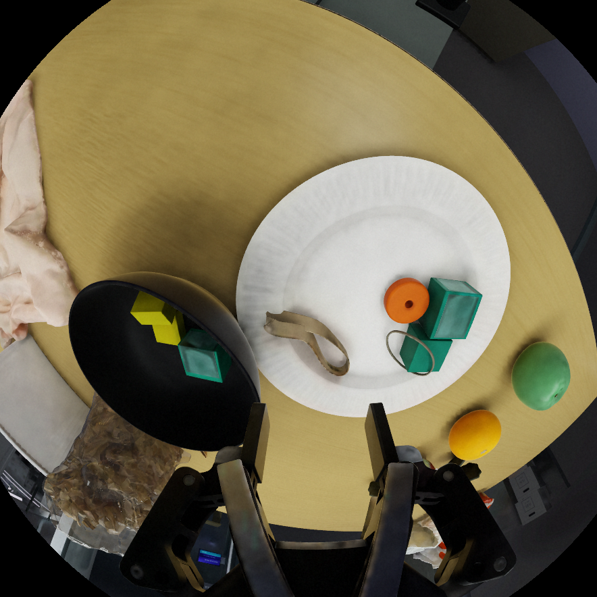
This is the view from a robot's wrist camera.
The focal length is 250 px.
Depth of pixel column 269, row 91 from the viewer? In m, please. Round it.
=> 0.12
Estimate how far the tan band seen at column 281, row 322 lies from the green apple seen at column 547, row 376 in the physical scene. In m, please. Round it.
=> 0.28
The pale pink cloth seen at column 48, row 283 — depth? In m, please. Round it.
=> 0.16
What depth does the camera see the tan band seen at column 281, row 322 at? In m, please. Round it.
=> 0.18
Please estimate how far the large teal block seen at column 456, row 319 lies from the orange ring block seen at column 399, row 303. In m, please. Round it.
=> 0.05
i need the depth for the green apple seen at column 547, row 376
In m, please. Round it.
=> 0.15
